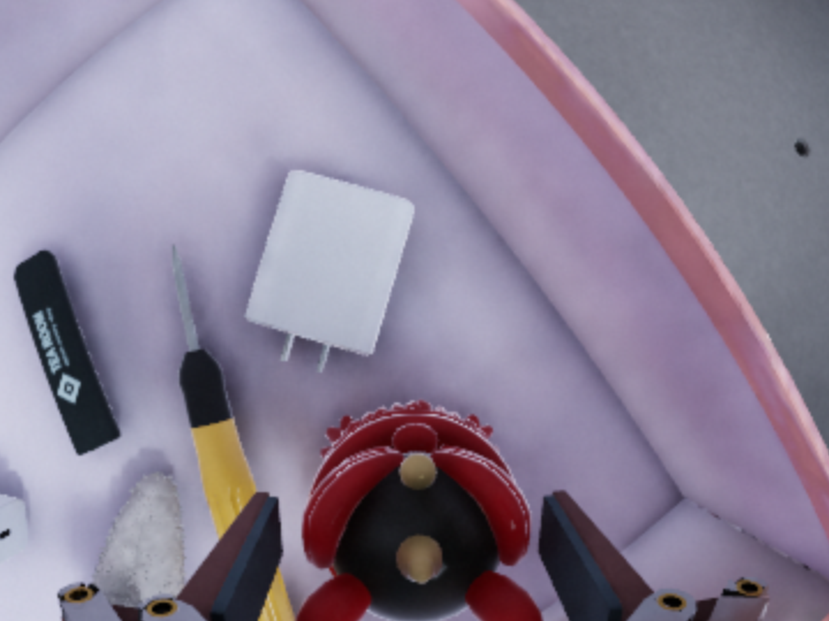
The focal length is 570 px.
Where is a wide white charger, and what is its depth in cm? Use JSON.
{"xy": [328, 290], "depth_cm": 17.5}
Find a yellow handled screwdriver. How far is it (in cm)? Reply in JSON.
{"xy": [213, 435], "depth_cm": 18.5}
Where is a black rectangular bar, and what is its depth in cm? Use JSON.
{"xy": [58, 313], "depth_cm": 18.9}
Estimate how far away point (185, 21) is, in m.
0.205
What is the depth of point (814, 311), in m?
0.263
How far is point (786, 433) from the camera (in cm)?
9.9
